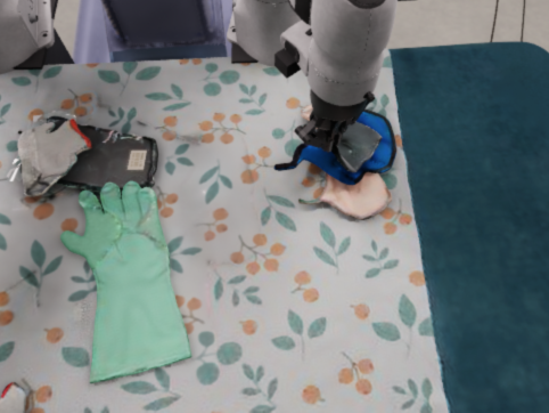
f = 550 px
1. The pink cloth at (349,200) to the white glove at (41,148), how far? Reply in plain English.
A straight line from the pink cloth at (349,200) to the white glove at (41,148) would be 19.4 inches long.
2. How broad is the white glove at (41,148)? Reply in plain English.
The true width of the white glove at (41,148) is 4.4 inches.
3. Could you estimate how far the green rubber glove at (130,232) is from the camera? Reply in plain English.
Looking through the camera, the green rubber glove at (130,232) is about 32.8 inches away.
